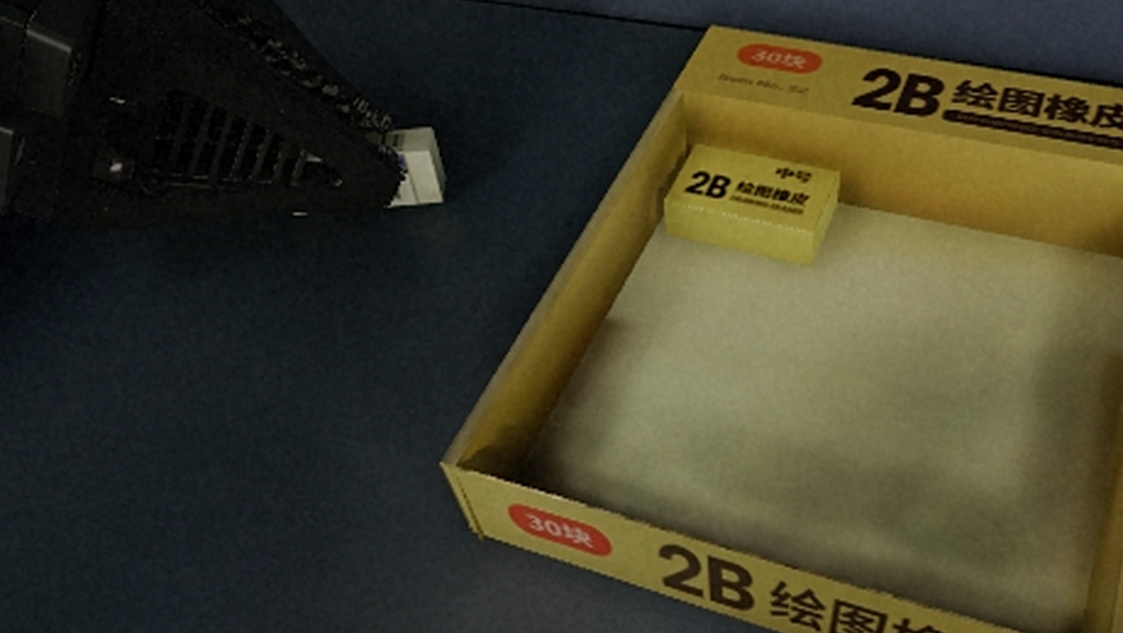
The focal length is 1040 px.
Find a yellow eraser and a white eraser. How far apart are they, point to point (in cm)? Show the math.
Yellow eraser: at (755, 206), depth ≈ 25.7 cm
White eraser: at (421, 142), depth ≈ 27.5 cm
Gap across the image ≈ 8.9 cm
Depth gap = 27.5 − 25.7 = 1.8 cm
Straight-line distance = √(gap across the image² + depth gap²) = √(8.9² + 1.8²) = 9.1 cm
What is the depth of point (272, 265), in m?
0.278
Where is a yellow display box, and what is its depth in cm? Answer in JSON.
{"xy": [997, 370], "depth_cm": 23.8}
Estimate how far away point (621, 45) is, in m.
0.326
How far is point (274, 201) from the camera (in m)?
0.274
